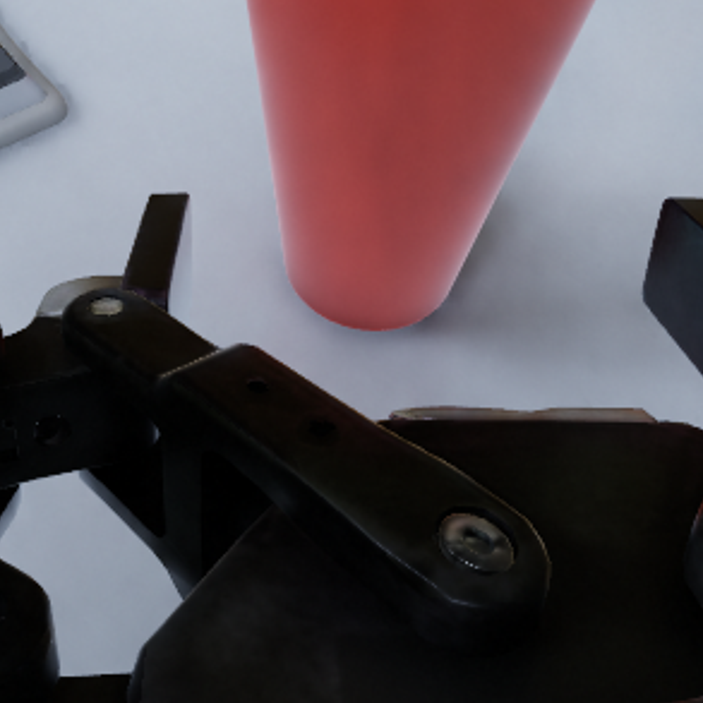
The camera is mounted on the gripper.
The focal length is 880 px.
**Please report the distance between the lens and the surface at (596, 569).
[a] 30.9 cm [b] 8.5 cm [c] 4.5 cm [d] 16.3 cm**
b

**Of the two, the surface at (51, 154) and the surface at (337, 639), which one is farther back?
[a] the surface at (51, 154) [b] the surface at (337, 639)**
a

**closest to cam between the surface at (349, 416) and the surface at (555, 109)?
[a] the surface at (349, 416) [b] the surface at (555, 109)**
a

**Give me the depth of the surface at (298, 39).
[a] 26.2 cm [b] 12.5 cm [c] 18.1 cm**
c

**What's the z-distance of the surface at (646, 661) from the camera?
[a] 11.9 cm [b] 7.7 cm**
b

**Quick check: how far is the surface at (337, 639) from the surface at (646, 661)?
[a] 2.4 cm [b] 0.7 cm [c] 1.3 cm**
a

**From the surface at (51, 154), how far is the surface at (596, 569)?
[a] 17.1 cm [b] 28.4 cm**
b

